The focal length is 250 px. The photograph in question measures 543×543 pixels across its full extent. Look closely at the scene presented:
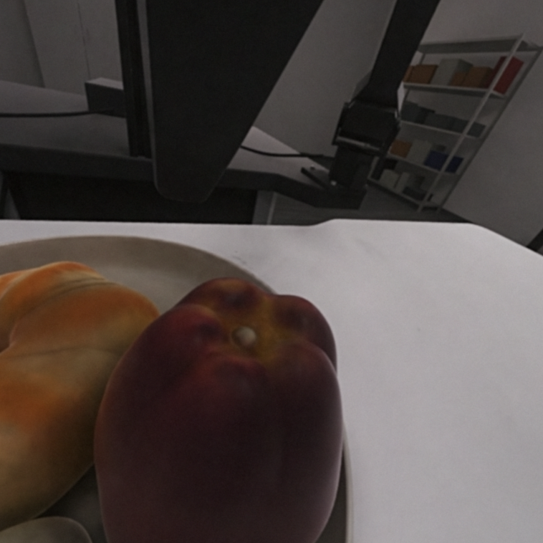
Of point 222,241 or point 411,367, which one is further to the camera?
point 222,241

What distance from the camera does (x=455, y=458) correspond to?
13.2 centimetres

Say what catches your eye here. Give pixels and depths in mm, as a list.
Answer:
- dark red fruit (210, 368): 48 mm

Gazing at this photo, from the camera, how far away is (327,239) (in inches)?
12.10

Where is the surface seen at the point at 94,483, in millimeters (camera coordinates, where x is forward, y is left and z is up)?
(90, 64, -76)

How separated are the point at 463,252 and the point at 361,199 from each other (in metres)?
0.175

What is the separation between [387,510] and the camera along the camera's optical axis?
0.356 ft

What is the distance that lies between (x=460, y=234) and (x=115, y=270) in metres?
0.513

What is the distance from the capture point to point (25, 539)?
0.056 metres

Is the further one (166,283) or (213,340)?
(166,283)

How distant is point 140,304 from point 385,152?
0.413 meters

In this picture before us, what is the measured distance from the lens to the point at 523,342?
0.741 ft

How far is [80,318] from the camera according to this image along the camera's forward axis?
8.9 centimetres

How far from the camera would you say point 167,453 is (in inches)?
1.78

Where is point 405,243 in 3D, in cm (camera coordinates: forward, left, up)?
(35.3, -18.6, 4.0)

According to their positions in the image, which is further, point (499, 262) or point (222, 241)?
point (499, 262)

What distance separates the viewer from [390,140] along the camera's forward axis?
1.213 feet

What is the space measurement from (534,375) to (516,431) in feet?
0.232
